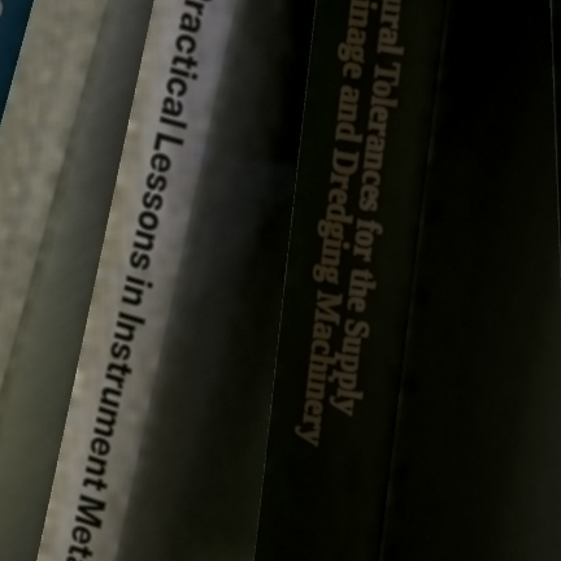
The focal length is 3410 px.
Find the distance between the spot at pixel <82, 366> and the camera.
around 0.589 m
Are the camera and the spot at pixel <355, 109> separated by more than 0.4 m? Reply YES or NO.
YES
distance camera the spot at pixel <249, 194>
around 0.604 m
